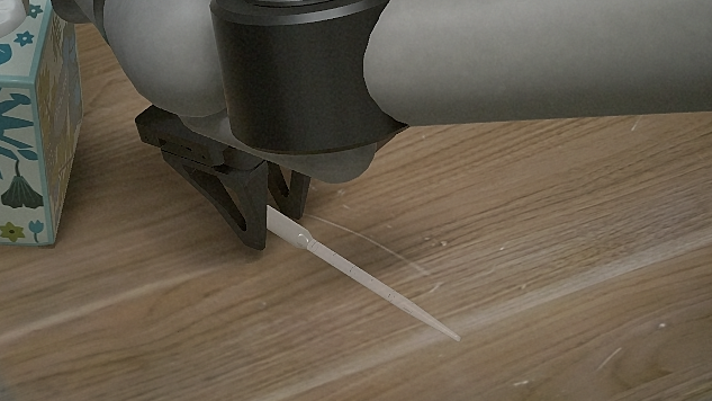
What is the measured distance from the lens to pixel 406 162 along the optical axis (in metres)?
1.660

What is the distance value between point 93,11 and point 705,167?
0.495m

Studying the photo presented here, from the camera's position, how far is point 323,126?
1.164m

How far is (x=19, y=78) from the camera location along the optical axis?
151.7 centimetres

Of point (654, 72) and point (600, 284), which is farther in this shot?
point (600, 284)

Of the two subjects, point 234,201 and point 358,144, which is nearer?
point 358,144

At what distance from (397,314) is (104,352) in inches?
6.55

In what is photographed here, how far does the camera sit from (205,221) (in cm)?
162.5

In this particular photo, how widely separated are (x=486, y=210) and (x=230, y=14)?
1.610 ft

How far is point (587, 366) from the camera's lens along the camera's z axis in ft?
5.065

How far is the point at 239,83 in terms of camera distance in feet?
3.854

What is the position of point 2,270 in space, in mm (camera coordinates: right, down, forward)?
(-203, 40, 1596)

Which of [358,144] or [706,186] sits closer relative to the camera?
[358,144]

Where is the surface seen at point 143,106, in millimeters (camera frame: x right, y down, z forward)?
(-129, -57, 1696)

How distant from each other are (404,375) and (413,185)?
0.495ft

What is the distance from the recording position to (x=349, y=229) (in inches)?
63.80

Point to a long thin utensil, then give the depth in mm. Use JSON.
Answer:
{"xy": [272, 219], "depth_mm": 1610}

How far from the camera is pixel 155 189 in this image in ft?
5.394
